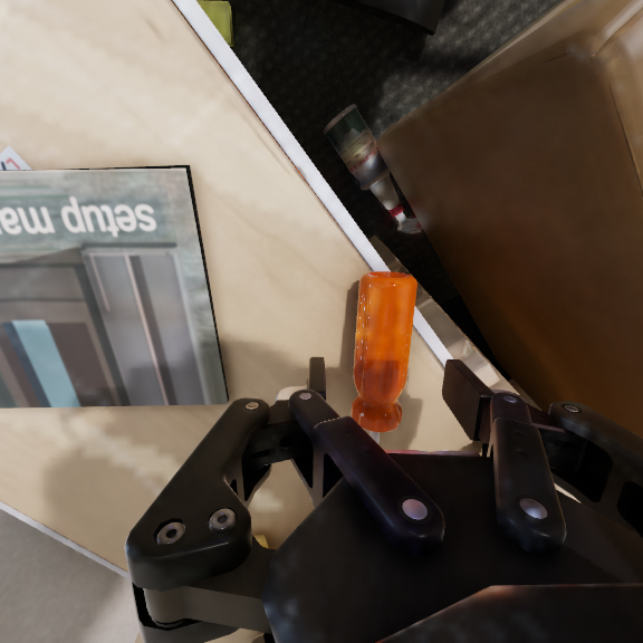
Is pixel x=104, y=572 at a distance of less than 26 cm from the tips of the gripper fingers? Answer yes or no.
No
I need to center on pixel x=19, y=44. Shift left or right? Tell me briefly.
Easy: left.
At what distance from the camera does pixel x=19, y=44 appear? Tell me briefly.
Pixel x=19, y=44 sits about 13.8 cm away.
If the hand keeps moving straight where it points, how far until the fingertips are level with pixel x=41, y=341? Tell me briefly.
3.0 cm from the fingertips.
State whether pixel x=41, y=341 appears left or right of the gripper. Tell me briefly.
My answer: left.
Am I supposed to move up or down in my camera frame to point at pixel x=19, y=44? Tell me briefly.
Shift up.
